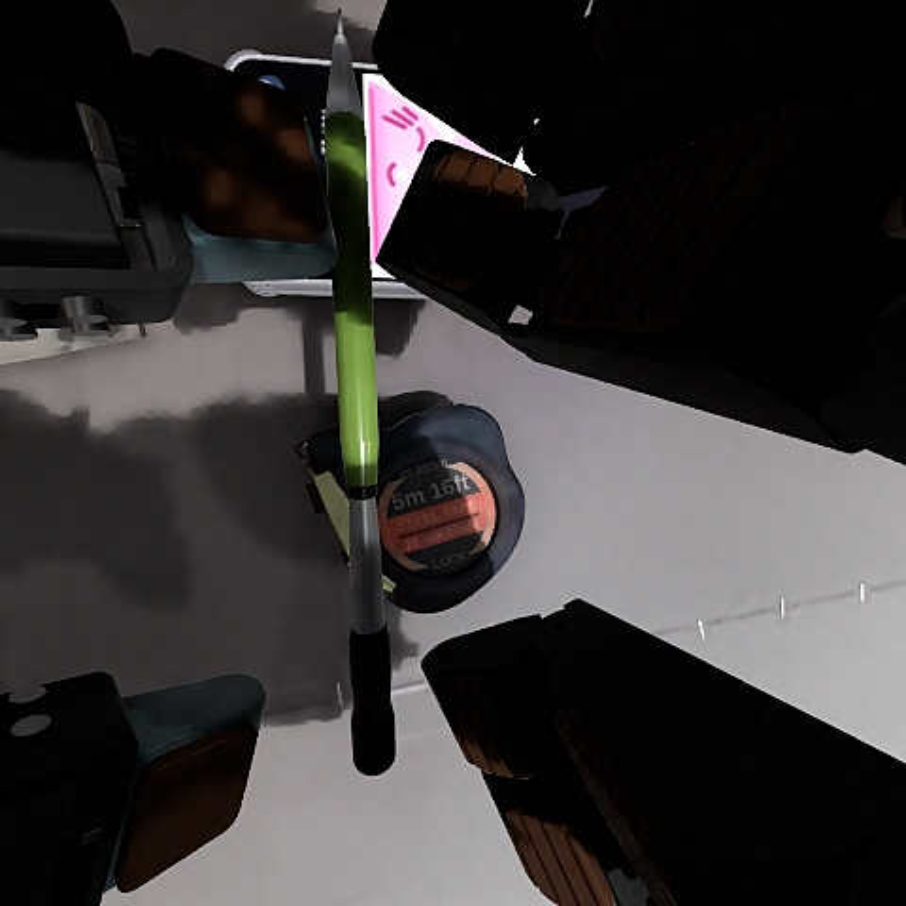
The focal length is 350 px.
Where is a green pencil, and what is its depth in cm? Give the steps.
Pixel: (357, 442)
Endpoints: (340, 9), (375, 775)
Size in pixels = √((375 - 340)² + (775 - 9)²) = 767 px
Actual size ≈ 14.2 cm
Distance from the camera = focal length × actual size / size in pixels = 350 × 14.2 / 767 = 6.5 cm
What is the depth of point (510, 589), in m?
0.154
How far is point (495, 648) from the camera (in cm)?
6.7
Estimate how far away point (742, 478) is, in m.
0.159
